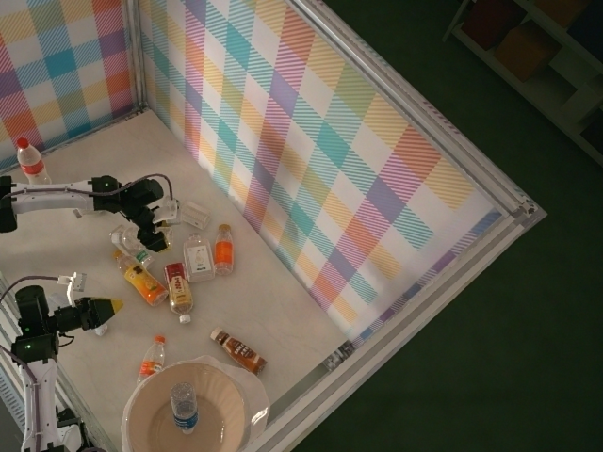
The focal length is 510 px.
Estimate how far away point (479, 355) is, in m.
2.531
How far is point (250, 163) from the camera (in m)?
1.526
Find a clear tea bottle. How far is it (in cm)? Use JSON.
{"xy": [190, 210], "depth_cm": 167.3}
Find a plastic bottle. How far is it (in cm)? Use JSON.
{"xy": [180, 405], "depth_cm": 129.5}
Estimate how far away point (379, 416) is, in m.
2.293
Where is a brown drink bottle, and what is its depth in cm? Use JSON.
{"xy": [249, 354], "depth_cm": 149.1}
